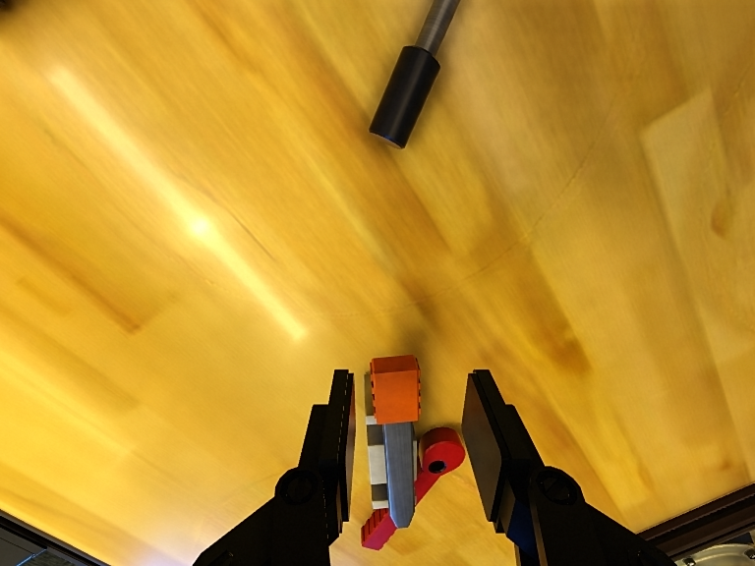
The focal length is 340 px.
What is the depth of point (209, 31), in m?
0.140
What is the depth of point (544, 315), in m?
0.207
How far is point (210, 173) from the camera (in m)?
0.162
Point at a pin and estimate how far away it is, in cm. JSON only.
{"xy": [391, 129], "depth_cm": 14.0}
